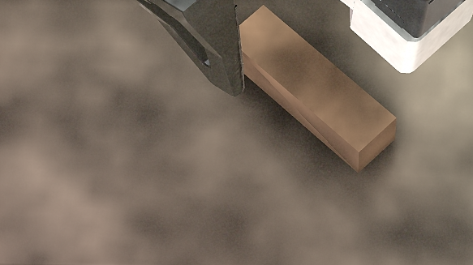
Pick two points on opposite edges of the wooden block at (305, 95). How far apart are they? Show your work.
Real size ~ 2.6 cm
Edges: (290, 113), (333, 64)
Apparent size = sqrt((333 - 290)**2 + (113 - 64)**2) = 65 px
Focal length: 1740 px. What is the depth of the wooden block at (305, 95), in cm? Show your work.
Depth = focal length * real size / apparent size = 1740 * 2.6 / 65 = 69.6 cm
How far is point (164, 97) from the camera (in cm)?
66.5
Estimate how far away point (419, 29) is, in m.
0.517
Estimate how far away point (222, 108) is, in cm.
66.3
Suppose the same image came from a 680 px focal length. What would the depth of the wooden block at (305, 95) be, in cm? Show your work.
Depth = focal length * real size / apparent size = 680 * 2.6 / 65 = 27.2 cm
